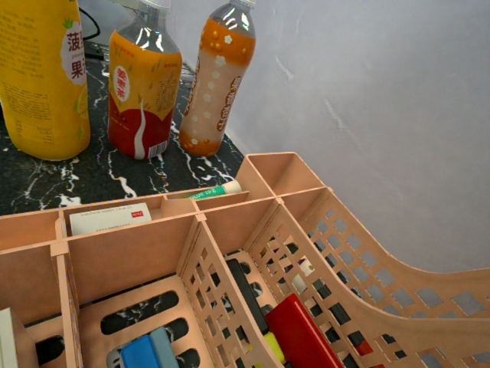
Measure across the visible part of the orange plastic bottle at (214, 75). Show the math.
Actual span ~ 5.9 cm
Edges: (195, 71), (241, 82)
Apparent span = sqrt((241 - 195)**2 + (82 - 71)**2) = 47 px
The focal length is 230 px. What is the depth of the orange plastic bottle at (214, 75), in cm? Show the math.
Depth = focal length * actual span / apparent span = 230 * 5.9 / 47 = 28.9 cm
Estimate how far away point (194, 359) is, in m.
0.179
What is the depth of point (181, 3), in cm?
61.0
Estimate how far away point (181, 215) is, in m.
0.160
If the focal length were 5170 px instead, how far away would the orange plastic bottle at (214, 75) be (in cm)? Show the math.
Depth = focal length * actual span / apparent span = 5170 * 5.9 / 47 = 649.0 cm
